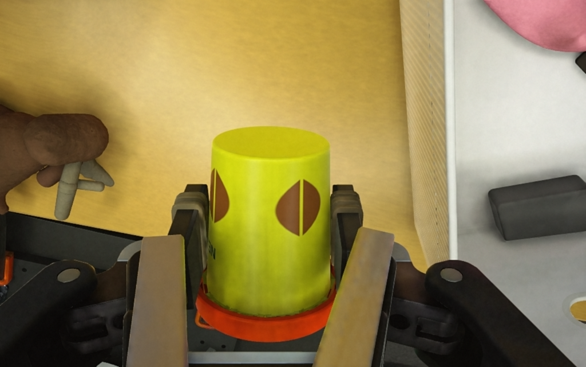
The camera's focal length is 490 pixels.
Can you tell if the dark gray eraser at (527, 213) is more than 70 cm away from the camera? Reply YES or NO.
NO
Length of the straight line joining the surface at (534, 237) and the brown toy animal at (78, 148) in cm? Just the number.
37.4
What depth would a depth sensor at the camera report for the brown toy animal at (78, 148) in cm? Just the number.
36.4
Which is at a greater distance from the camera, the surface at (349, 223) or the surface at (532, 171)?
surface at (532, 171)
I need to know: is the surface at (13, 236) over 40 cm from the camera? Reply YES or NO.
YES
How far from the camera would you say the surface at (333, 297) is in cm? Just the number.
15.7
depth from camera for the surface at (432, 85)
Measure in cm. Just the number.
27.1
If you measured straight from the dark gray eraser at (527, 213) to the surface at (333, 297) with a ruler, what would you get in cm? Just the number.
30.9
